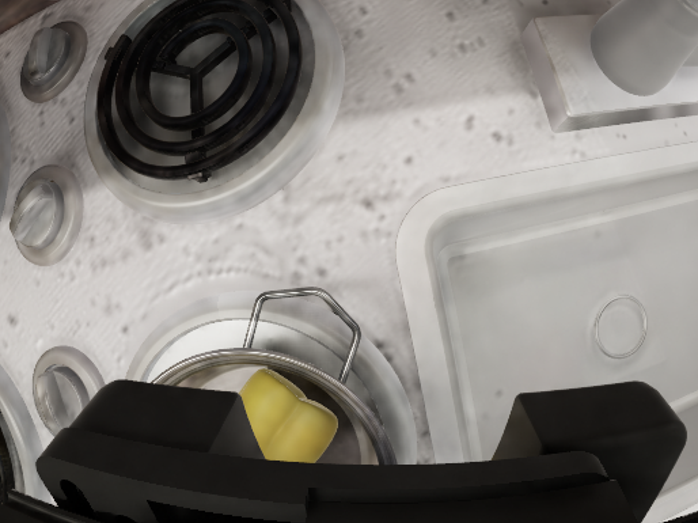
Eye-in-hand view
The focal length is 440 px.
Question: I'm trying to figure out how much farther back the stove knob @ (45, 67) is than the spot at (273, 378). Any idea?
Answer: 1.9 inches

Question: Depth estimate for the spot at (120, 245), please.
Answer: 7.4 inches

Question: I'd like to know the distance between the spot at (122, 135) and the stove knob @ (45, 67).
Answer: 3.1 inches

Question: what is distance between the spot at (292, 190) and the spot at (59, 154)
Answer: 5.4 inches

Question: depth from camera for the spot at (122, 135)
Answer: 7.3 inches

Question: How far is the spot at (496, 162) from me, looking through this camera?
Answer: 6.8 inches

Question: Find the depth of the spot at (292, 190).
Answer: 7.1 inches

